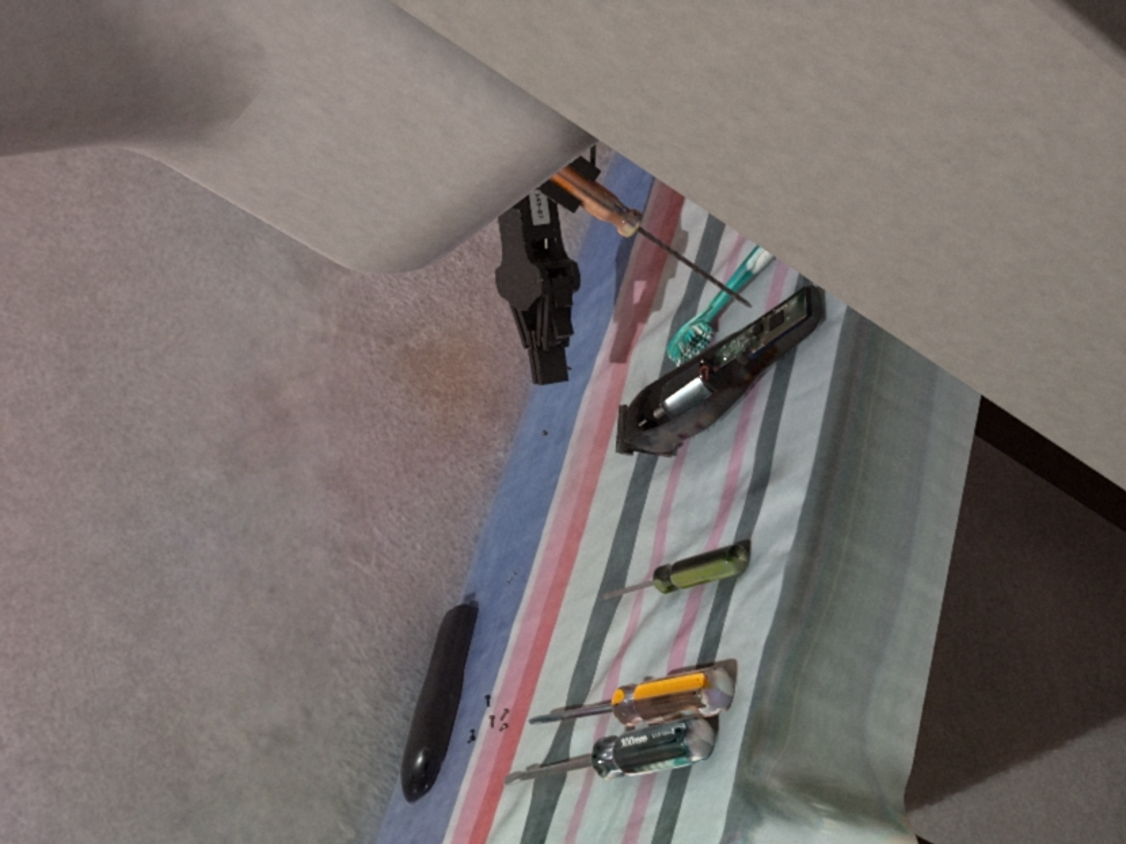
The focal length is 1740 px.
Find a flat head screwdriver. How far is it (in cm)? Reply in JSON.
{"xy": [691, 749], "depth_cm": 80.3}
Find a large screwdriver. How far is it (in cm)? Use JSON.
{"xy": [676, 706], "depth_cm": 82.6}
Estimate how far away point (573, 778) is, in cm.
91.6
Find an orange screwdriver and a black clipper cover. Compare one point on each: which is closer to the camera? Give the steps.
Orange screwdriver: pixel (569, 178), depth ≈ 87.0 cm
Black clipper cover: pixel (449, 634), depth ≈ 111.0 cm
Depths: 87.0 < 111.0
Closer: orange screwdriver
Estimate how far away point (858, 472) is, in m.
0.868
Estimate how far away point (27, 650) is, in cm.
98.7
